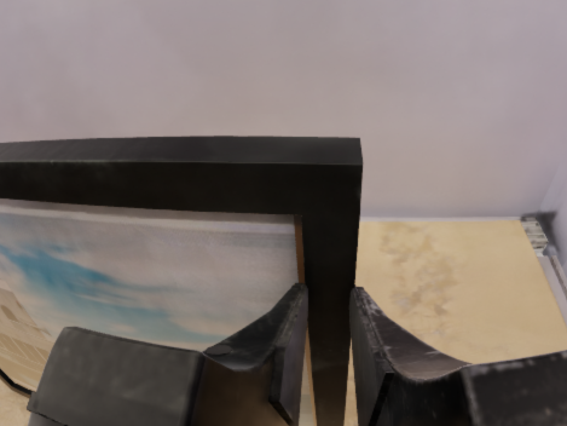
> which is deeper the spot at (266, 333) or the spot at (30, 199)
The spot at (30, 199).
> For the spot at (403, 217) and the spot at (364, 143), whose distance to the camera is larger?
The spot at (403, 217).
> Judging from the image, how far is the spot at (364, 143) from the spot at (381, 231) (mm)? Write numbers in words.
One hundred thirty-nine millimetres.
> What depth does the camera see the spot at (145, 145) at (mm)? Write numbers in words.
One hundred twenty-eight millimetres.
